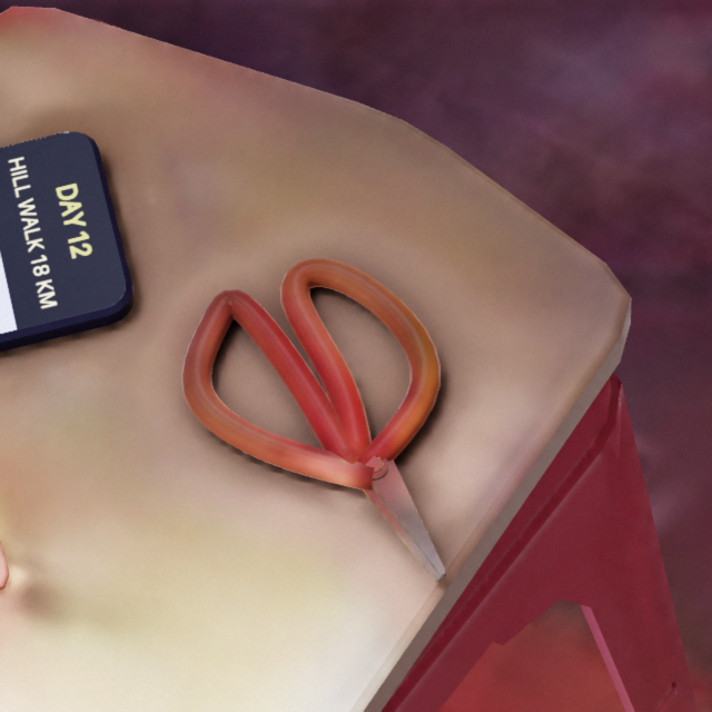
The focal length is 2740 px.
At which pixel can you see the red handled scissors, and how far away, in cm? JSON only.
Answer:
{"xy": [347, 423], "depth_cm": 91.6}

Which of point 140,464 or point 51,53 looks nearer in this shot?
point 140,464

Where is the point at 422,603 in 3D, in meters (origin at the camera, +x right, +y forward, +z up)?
(0.021, 0.889, -0.080)

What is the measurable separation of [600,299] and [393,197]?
0.09 meters

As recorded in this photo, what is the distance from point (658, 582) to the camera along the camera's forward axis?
1.12 meters

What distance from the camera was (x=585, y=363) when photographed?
3.063ft

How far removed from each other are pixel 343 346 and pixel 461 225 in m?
0.06

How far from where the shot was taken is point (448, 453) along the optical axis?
3.013 feet

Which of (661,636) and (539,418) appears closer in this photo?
(539,418)

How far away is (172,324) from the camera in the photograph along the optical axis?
3.132ft

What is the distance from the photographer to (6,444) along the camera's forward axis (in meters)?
0.93

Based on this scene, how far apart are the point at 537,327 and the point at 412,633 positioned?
0.12 meters

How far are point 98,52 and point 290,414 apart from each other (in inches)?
6.99

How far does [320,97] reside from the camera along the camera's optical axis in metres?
1.00

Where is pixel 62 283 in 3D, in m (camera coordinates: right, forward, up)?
(-0.102, 0.955, 0.025)

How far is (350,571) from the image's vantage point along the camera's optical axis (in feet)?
2.94

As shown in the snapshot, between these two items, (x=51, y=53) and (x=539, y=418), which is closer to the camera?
(x=539, y=418)

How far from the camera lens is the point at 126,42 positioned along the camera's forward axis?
1.02 m
